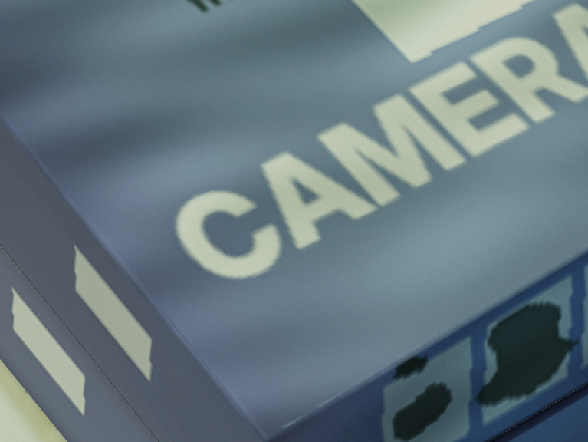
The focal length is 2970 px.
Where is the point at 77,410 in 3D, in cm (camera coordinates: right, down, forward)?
(-4.4, 3.8, 60.1)

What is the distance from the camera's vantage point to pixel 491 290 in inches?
21.77

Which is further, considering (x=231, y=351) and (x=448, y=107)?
(x=448, y=107)

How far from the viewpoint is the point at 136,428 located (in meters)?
0.581

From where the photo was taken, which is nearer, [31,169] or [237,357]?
[237,357]

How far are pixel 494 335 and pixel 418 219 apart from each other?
2.7 cm

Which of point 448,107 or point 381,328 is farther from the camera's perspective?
point 448,107

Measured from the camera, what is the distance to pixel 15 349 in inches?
24.32

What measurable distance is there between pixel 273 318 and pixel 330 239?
0.075 feet

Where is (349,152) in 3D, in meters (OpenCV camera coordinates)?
(0.011, -0.013, 0.578)

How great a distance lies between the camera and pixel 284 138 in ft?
1.905

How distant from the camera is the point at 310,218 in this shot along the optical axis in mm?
566

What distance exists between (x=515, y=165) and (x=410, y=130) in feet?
0.073

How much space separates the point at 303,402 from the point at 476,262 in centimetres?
4.7

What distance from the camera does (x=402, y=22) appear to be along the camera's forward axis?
1.980ft

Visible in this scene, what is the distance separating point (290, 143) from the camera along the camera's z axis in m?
0.580

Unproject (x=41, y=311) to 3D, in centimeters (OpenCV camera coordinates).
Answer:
(-5.1, 1.8, 60.1)

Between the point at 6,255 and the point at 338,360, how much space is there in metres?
0.095

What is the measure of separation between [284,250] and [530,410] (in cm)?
5.8

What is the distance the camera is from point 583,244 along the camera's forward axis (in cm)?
56.1

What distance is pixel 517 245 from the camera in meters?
0.561
